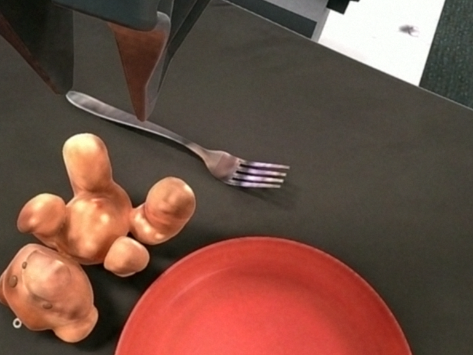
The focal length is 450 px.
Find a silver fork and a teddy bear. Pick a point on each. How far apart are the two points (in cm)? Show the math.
Silver fork: pixel (222, 170), depth ~ 34.4 cm
Teddy bear: pixel (90, 223), depth ~ 26.2 cm
Offset across the image ~ 8.6 cm
Depth offset = 34.4 - 26.2 = 8.2 cm
Distance = sqrt(offset across the image**2 + depth offset**2) = sqrt(8.6**2 + 8.2**2) = 11.9 cm
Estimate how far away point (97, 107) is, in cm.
35.2
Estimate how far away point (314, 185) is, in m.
0.352
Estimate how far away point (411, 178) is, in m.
0.368
